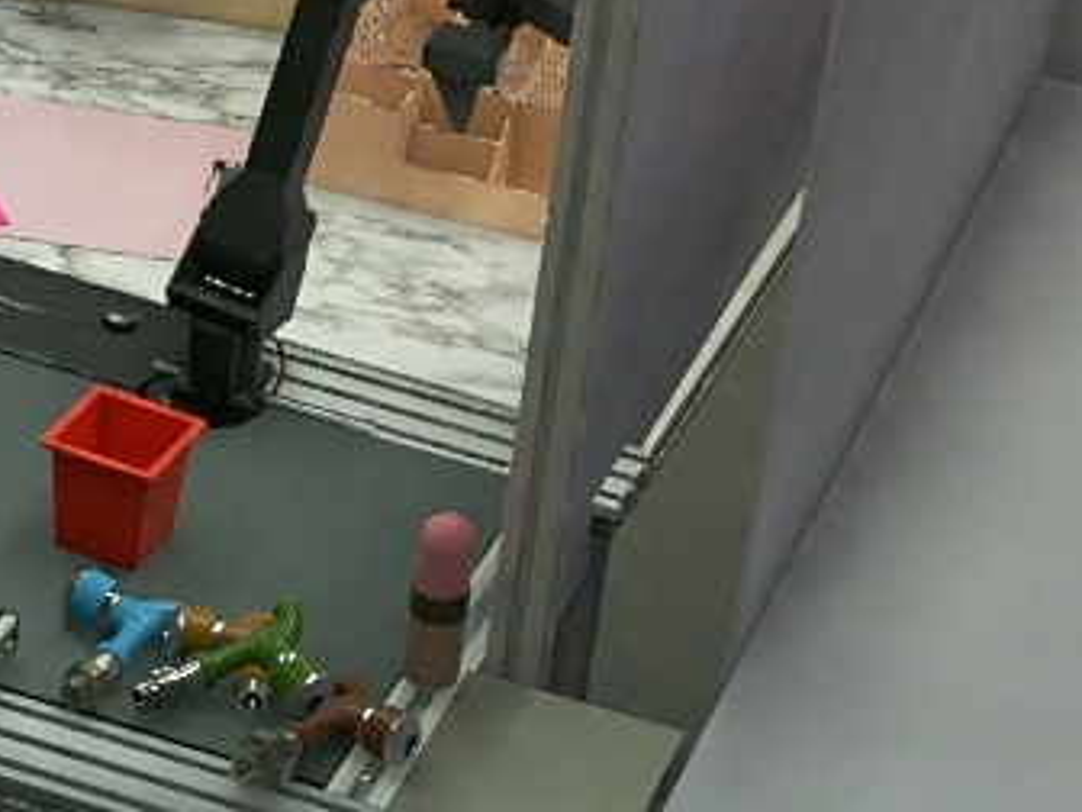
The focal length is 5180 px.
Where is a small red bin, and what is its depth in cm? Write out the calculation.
Location: (117, 436)
Edges: (83, 557), (136, 396)
Apparent size = sqrt((136 - 83)^2 + (557 - 396)^2) = 169 px
Physical size: about 12.2 cm
Distance = focal length * physical size / apparent size = 5180 * 12.2 / 169 = 373.9 cm
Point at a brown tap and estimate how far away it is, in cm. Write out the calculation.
Location: (339, 713)
Edges: (235, 747), (411, 713)
Apparent size = sqrt((411 - 235)^2 + (747 - 713)^2) = 179 px
Physical size: about 12.5 cm
Distance = focal length * physical size / apparent size = 5180 * 12.5 / 179 = 361.7 cm
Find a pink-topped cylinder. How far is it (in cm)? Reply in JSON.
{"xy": [436, 655], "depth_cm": 363.3}
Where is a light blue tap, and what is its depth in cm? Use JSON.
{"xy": [98, 607], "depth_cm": 364.2}
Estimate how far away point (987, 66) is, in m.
4.258
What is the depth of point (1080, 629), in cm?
386.0
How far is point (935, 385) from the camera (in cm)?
413.9
